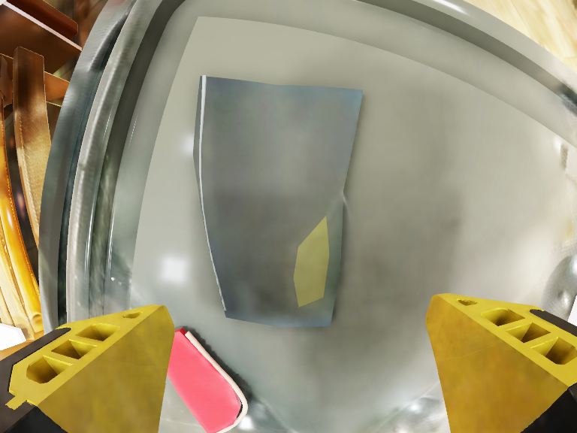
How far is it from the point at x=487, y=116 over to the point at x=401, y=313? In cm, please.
I get 13.8 cm.

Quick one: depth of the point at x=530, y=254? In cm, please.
Its depth is about 15.2 cm.

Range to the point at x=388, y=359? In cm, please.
That's 16.0 cm.

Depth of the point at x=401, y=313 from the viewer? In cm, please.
Maybe 15.7 cm.

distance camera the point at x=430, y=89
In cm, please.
14.6 cm or so.

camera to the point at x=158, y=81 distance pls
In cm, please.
16.1 cm from the camera.

